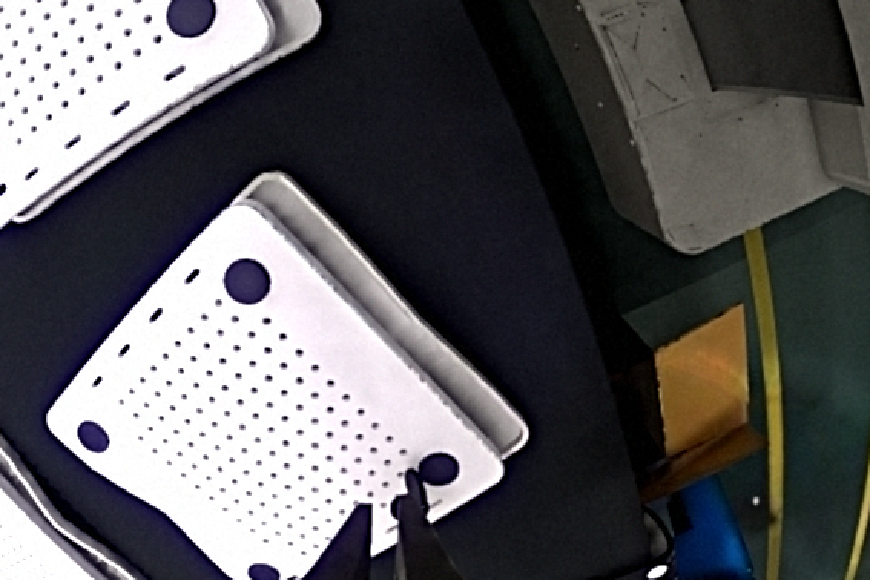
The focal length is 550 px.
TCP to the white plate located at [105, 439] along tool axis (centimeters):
3.4
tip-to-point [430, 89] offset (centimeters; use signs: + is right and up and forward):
(0.8, 8.4, 4.9)
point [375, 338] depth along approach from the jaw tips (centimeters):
3.6
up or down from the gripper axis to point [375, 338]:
up
